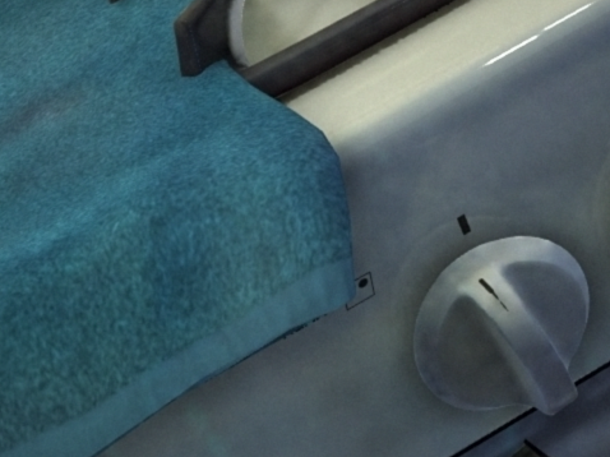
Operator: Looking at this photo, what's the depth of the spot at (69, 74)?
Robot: 0.362 m
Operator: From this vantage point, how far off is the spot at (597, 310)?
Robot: 0.317 m
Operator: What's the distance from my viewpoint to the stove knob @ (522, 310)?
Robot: 0.275 m
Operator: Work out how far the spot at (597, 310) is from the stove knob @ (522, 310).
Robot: 0.054 m
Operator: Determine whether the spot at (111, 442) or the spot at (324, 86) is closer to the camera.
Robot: the spot at (111, 442)
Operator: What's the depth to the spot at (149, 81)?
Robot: 0.323 m
